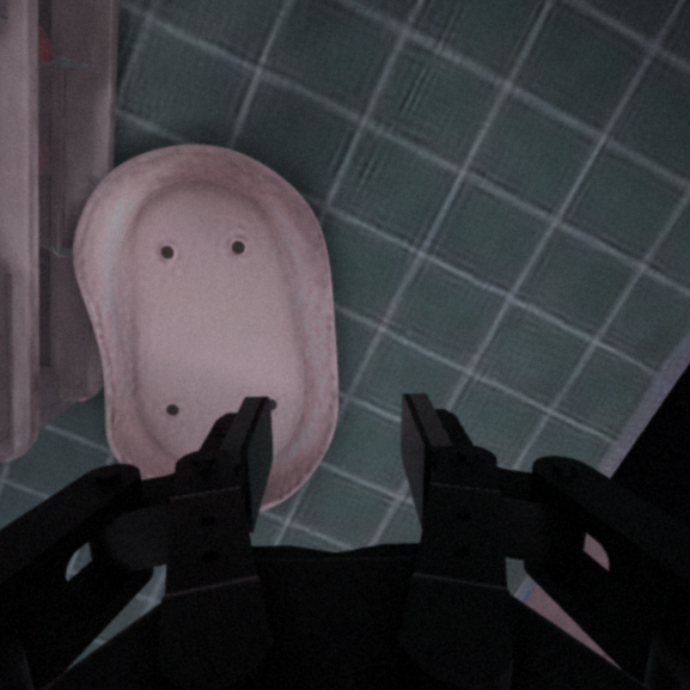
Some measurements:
Input: The point at (580, 127) and the point at (301, 632): distance (cm)?
Output: 23.2
Input: So which is further, the point at (301, 632) or the point at (580, 127)?
Output: point at (580, 127)
Input: please estimate depth for the point at (134, 629)
Report lengths in cm.
Output: 6.9
